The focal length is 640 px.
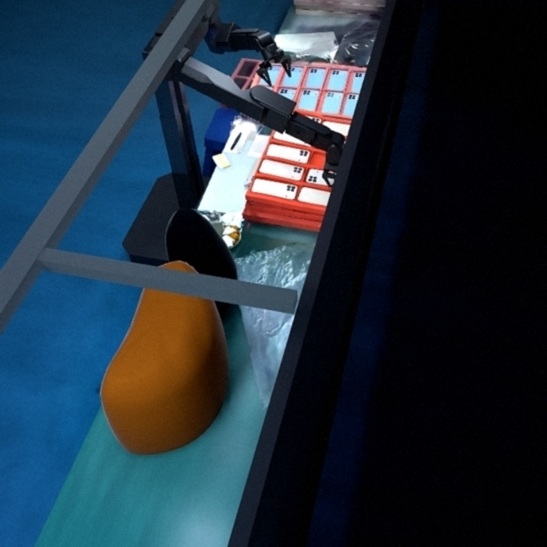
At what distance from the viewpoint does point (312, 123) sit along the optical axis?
7.410 ft

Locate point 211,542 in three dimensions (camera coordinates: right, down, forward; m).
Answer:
(-0.167, 0.726, 1.715)

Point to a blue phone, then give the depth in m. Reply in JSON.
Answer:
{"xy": [339, 85], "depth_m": 2.977}

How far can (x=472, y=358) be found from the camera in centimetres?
286.8

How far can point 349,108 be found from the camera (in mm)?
2850

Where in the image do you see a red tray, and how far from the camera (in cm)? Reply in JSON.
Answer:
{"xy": [316, 161], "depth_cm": 252.1}

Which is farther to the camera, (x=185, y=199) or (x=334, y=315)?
(x=185, y=199)

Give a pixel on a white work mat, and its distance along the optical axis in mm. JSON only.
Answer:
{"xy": [232, 194], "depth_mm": 2585}

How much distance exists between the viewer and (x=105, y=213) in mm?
3608

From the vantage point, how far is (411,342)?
9.650ft

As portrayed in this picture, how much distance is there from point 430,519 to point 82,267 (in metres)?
1.866

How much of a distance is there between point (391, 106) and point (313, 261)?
177.9cm

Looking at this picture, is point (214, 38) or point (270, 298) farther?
point (214, 38)

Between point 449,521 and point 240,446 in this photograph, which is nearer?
point 240,446

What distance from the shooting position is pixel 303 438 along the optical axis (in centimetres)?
147.8

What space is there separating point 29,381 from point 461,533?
1963 mm

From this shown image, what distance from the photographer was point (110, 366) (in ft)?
5.538

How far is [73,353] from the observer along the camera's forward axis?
9.852 ft

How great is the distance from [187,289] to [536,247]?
265.7 cm

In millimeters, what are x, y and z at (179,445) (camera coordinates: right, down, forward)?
(-279, 509, 1878)
